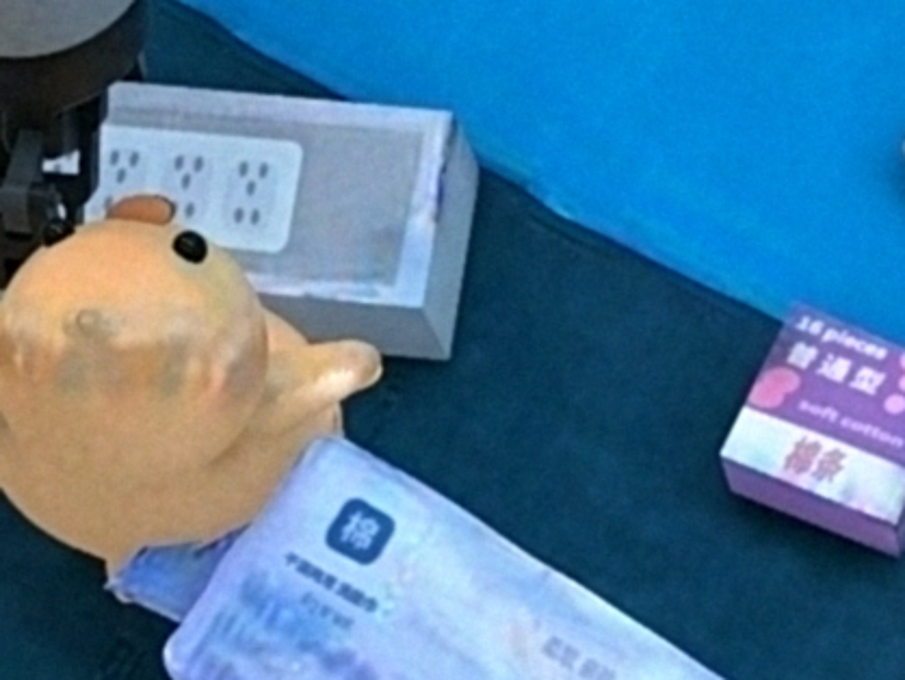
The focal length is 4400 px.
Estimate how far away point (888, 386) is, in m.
1.62
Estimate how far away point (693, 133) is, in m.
1.71
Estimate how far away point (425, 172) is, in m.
1.64
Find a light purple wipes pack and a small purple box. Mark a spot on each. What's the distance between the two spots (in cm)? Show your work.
Light purple wipes pack: at (379, 665), depth ~ 152.6 cm
Small purple box: at (797, 440), depth ~ 161.2 cm
Difference in the image plane ~ 16.1 cm
Depth difference = 161.2 - 152.6 = 8.6 cm
Distance = sqrt(difference in the image plane**2 + depth difference**2) = sqrt(16.1**2 + 8.6**2) = 18.3 cm
